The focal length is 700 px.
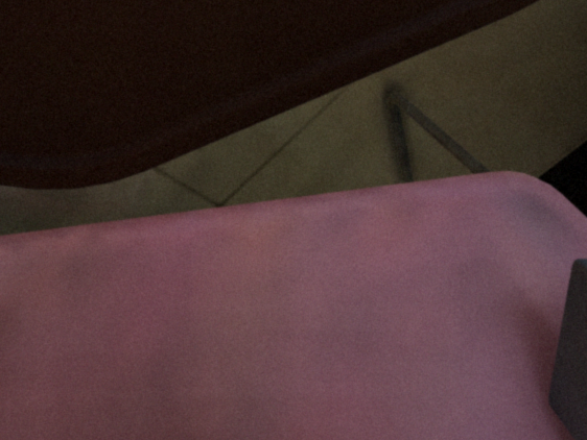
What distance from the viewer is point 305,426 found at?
0.255 ft

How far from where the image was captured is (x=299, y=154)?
80.7 centimetres

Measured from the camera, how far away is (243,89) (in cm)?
15.4

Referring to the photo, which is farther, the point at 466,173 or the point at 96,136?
the point at 466,173

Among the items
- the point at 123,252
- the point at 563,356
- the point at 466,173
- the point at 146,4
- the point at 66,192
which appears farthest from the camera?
the point at 466,173

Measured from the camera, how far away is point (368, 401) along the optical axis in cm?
8.1

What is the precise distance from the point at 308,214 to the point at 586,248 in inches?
1.61

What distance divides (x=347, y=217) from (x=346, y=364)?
2.8 cm

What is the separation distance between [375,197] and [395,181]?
0.776 m

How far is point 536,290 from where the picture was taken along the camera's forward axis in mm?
97

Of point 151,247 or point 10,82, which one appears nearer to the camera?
point 151,247

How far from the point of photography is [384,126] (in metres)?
0.813

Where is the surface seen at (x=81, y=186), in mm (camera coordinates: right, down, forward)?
(-48, -8, 158)

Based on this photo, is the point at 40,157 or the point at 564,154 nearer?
the point at 40,157

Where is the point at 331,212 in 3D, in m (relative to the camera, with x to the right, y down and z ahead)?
(0.006, -0.001, 0.107)

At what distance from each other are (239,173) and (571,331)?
73.5 cm

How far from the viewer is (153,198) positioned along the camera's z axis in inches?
31.19

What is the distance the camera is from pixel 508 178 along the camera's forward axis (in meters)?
0.117

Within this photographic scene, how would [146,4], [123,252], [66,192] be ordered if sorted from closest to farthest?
[123,252], [146,4], [66,192]

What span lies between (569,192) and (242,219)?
3.139 feet

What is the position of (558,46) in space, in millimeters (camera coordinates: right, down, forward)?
(295, -194, 801)

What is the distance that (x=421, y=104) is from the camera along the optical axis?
0.805 m

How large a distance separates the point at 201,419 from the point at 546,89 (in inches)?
33.10
